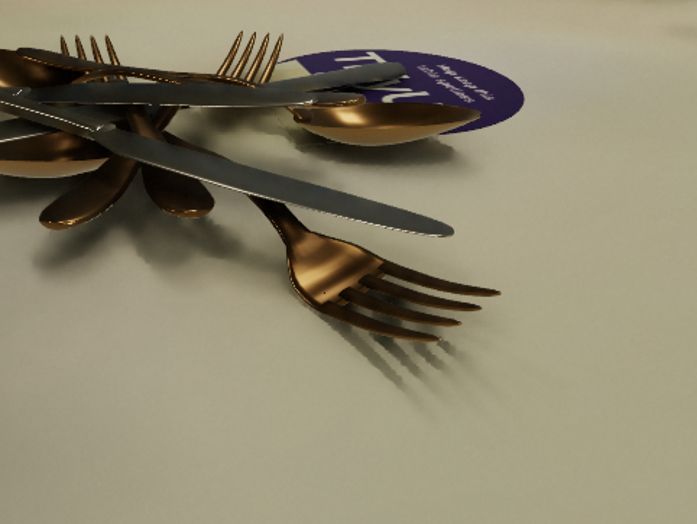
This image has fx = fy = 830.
Of the copper fork near (314, 258) and the copper spoon near (396, 125), the shallower in depth is the copper fork.
Of the silver knife near (96, 132) and the surface at (7, 356), the shallower in depth is the surface at (7, 356).
Of the surface at (689, 291) and the surface at (349, 80), the shallower in depth is the surface at (689, 291).
Of the surface at (94, 317) and the surface at (155, 19), the shallower in depth is the surface at (94, 317).
